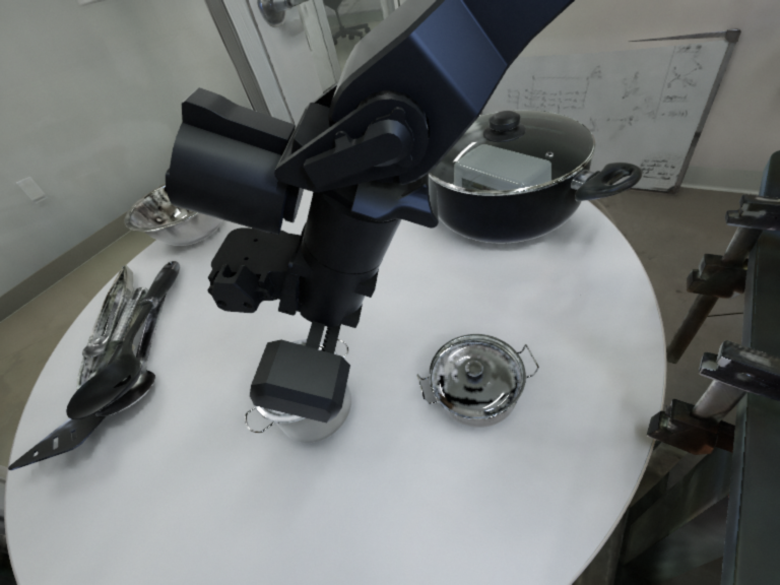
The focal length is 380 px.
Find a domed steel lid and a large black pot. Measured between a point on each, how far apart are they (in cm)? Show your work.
Domed steel lid: at (484, 383), depth ≈ 38.3 cm
Large black pot: at (463, 218), depth ≈ 55.9 cm
Offset across the image ≈ 20.1 cm
Depth offset = 55.9 − 38.3 = 17.6 cm
Total distance = √(offset across the image² + depth offset²) = √(20.1² + 17.6²) = 26.7 cm
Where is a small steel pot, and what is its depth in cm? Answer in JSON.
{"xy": [459, 339], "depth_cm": 43.7}
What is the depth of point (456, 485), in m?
0.367
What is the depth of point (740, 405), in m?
0.286
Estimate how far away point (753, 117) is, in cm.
139.7
